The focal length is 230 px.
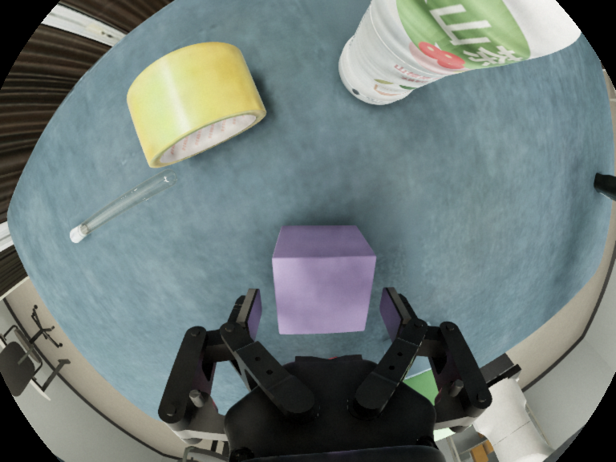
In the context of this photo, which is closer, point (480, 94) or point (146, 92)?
point (146, 92)

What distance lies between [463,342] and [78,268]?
46.4cm

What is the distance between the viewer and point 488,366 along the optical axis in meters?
0.393

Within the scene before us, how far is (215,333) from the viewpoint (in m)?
0.112

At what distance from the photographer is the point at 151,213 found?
209 mm

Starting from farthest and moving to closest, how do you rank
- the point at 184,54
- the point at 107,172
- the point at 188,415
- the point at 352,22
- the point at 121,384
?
the point at 121,384
the point at 107,172
the point at 352,22
the point at 184,54
the point at 188,415

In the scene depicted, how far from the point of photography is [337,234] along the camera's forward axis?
7.50 inches

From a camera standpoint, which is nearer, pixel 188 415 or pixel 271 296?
pixel 188 415

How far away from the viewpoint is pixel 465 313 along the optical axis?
263 millimetres

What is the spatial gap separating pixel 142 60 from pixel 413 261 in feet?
1.177

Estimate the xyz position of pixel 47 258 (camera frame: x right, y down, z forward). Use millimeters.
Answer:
(-479, 51, 232)

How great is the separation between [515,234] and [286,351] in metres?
0.341

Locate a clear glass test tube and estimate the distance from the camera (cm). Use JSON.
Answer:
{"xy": [107, 214], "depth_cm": 18.9}

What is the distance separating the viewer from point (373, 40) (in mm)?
85

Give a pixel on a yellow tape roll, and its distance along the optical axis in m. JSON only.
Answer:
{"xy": [187, 82], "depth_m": 0.094}

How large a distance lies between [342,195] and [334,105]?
80mm

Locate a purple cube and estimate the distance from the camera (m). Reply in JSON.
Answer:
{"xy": [322, 262], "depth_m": 0.151}

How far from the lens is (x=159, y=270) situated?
233 mm

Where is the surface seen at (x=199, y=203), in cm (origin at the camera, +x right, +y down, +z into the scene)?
(-10.4, -2.7, 20.6)

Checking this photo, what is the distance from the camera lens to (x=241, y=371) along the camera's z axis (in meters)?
0.096
